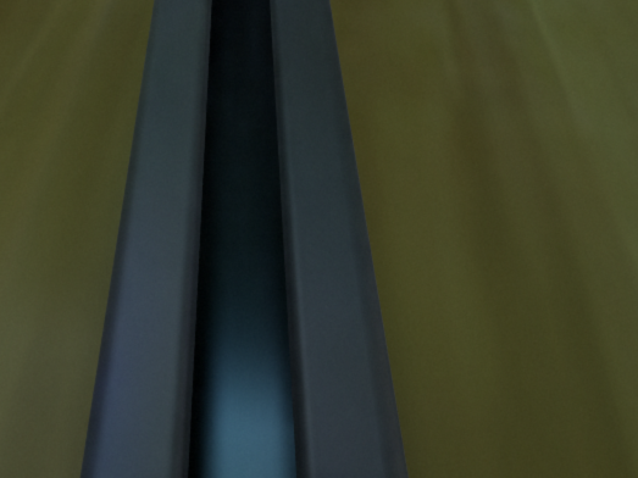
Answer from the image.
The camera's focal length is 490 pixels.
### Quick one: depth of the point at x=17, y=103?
around 171 mm

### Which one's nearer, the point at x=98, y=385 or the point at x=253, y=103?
the point at x=98, y=385

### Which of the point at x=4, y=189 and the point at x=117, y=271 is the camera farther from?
the point at x=4, y=189

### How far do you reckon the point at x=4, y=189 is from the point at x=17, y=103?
around 44 mm

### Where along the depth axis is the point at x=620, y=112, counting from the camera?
around 195 mm

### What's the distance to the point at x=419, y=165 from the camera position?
around 172 mm

